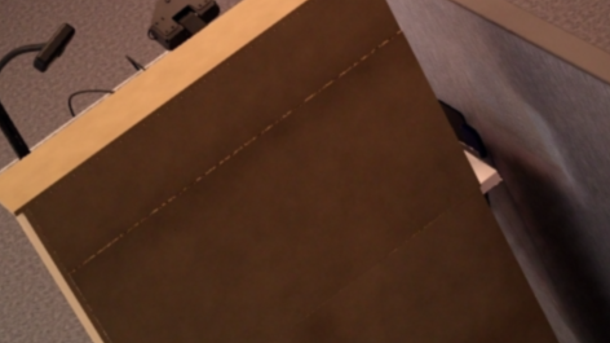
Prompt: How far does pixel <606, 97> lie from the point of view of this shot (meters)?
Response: 4.11

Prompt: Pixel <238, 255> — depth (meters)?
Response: 4.30

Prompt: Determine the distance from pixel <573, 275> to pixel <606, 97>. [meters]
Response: 0.72

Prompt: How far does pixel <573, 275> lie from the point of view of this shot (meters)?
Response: 4.78

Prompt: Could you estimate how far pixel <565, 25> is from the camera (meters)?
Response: 5.97

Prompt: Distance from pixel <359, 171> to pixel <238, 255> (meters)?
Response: 0.22

